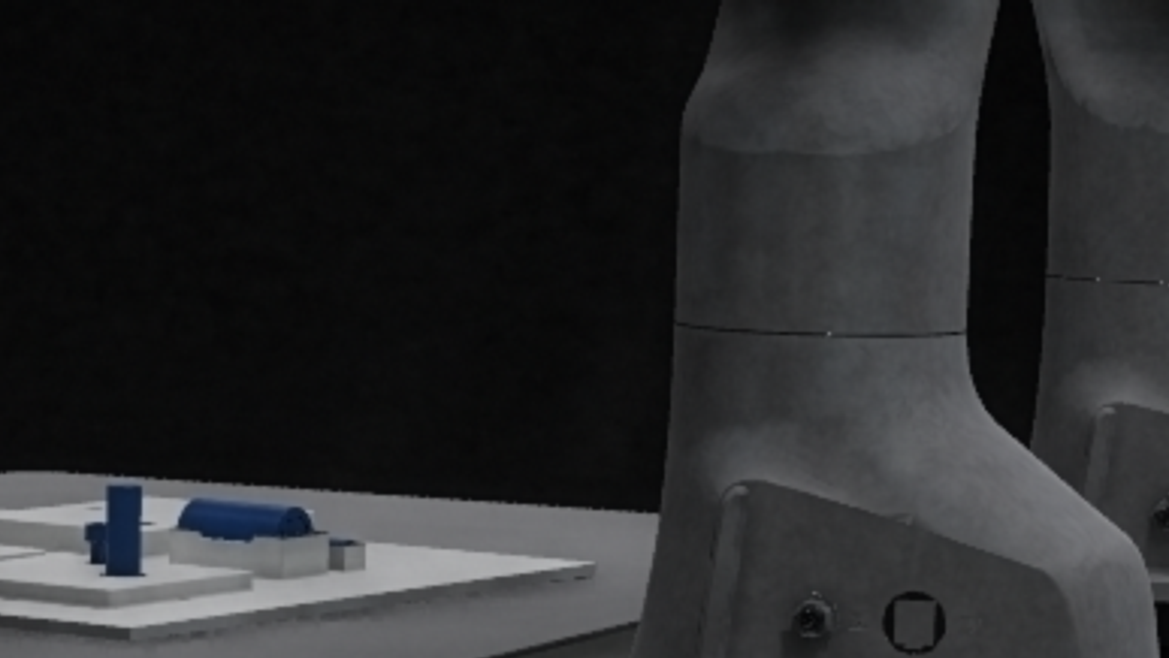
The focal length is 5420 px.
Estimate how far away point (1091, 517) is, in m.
2.027
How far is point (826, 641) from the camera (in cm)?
200.3
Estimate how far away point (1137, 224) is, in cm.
245.6
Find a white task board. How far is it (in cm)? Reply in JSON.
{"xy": [28, 565], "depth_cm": 250.0}
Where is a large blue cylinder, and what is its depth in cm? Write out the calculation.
Location: (222, 526)
Endpoints: (178, 516), (313, 527)
Size in the image = sqrt((313 - 178)^2 + (527 - 516)^2) = 135 px
True size: about 6.5 cm
Distance = focal length * true size / size in the image = 5420 * 6.5 / 135 = 261.0 cm
